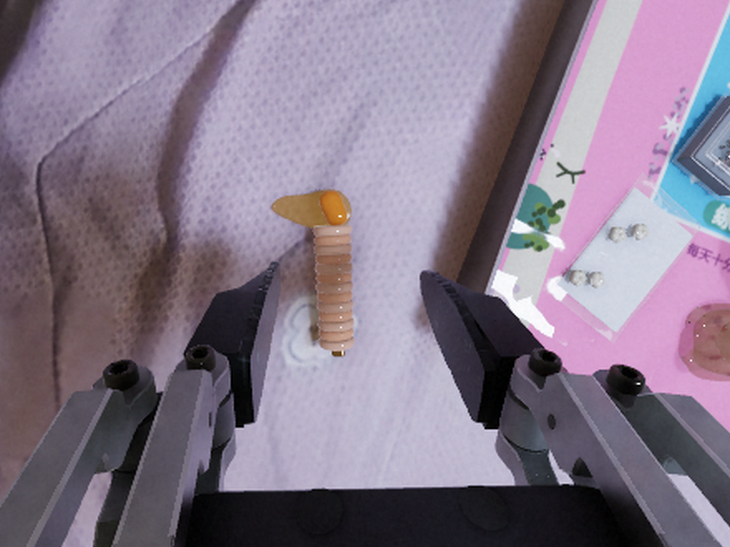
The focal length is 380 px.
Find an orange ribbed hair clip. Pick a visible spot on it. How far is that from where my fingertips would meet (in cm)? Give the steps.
Where the fingertips would meet: at (350, 274), depth: about 13.9 cm
Orange ribbed hair clip: at (324, 221), depth: about 18.1 cm
Ahead = object depth - fingertip depth = 18.1 - 13.9 = 4.2 cm
Right of the fingertips: about -1.0 cm
Down from the fingertips: about -2.3 cm
Total distance = sqrt(ahead^2 + right^2 + down^2) = sqrt(4.2^2 + (-1.0)^2 + (-2.3)^2) = 4.9 cm
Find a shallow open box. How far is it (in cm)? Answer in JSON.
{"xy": [579, 2], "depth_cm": 17.3}
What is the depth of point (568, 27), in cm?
17.7
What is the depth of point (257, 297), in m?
0.098
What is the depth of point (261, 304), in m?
0.096
